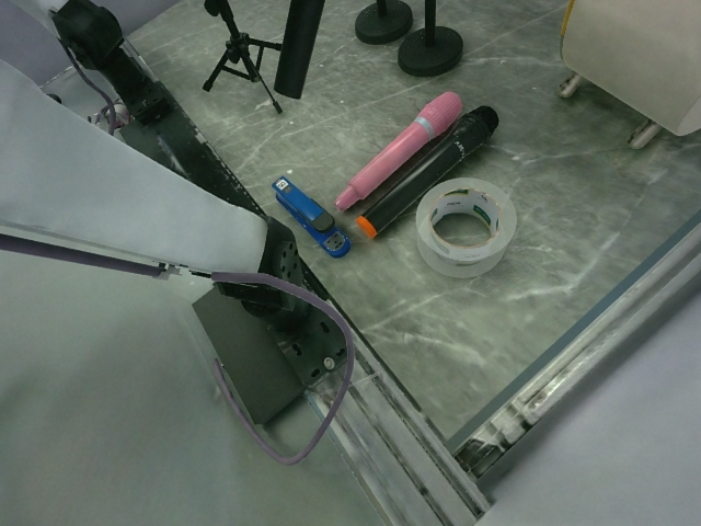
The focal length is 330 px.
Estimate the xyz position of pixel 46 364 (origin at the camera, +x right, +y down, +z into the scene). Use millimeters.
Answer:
(-450, 150, 489)

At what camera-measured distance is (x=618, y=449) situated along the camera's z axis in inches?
9.23

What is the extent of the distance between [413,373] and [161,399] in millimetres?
324

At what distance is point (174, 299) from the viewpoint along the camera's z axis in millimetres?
480

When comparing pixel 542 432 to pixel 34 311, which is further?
pixel 34 311

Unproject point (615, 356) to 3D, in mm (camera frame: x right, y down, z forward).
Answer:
(333, 118, 415)

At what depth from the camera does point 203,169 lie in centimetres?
57.3

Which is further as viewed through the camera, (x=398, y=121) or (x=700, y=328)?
(x=398, y=121)

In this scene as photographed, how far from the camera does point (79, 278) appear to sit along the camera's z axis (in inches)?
21.20

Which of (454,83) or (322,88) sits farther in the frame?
(322,88)

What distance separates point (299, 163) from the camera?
0.536 meters

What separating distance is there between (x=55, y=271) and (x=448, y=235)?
0.642m

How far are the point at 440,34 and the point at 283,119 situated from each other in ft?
1.004

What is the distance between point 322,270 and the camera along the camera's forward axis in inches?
17.76

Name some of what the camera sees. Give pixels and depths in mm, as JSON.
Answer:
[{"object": "pink microphone", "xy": [415, 133], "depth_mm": 465}, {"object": "clear tape roll", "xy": [487, 255], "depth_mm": 357}, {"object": "black tripod stand", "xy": [237, 37], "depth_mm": 534}]

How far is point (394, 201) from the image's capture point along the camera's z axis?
431mm

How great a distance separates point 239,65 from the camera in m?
0.676

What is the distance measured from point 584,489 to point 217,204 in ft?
1.045
